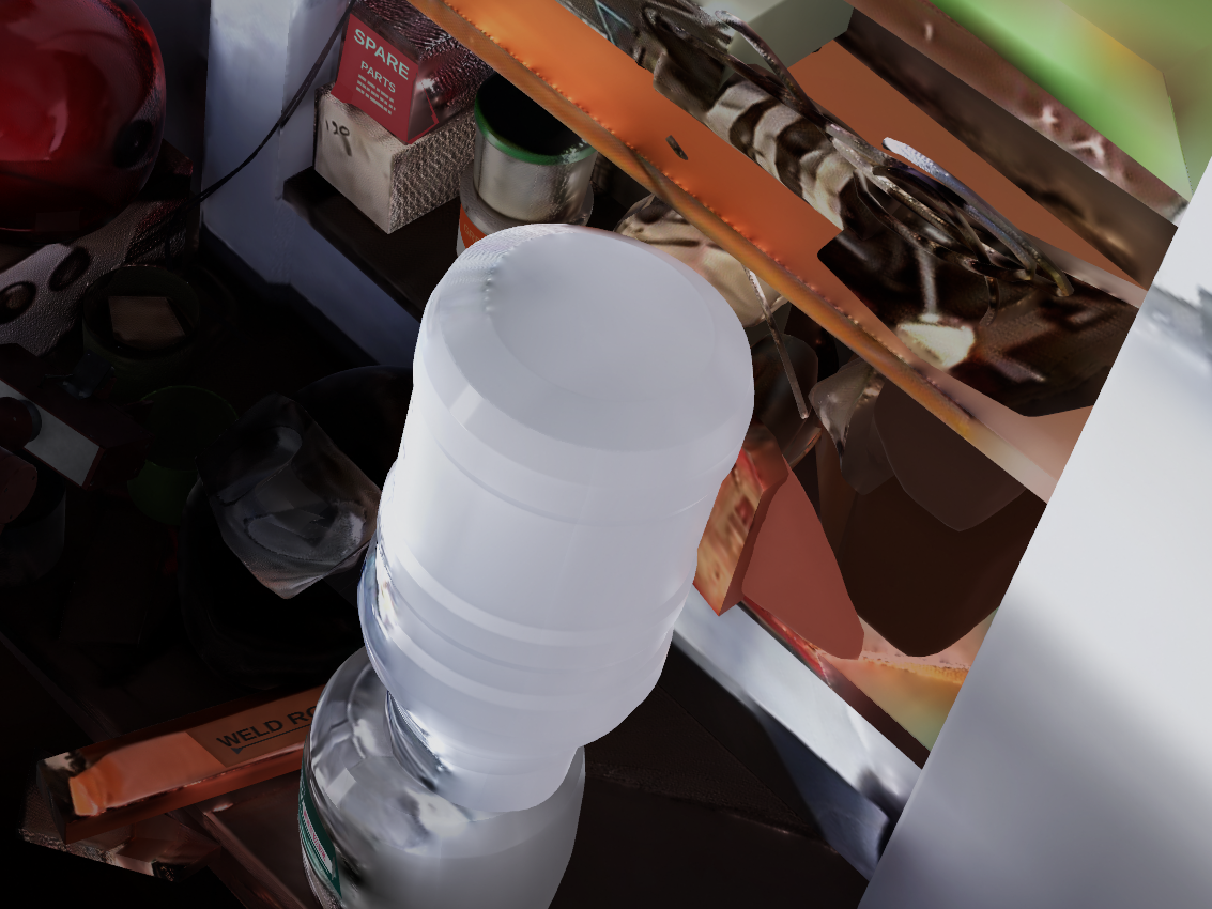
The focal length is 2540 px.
Teleop here, how wide is the upturned water jar at (599, 427) so I can set the jaws? Reply in plain English.

The width of the upturned water jar at (599, 427) is 0.2 metres.

For the log: distance between the upturned water jar at (599, 427) and the orange cardboard box at (183, 773)? Reply in plain English.

The real-world distance between the upturned water jar at (599, 427) and the orange cardboard box at (183, 773) is approximately 0.7 metres.

Which is farther out, the white box at (343, 137) or the upturned water jar at (599, 427)? Reply in plain English.

Given the white box at (343, 137) and the upturned water jar at (599, 427), the farther one from the lens is the white box.

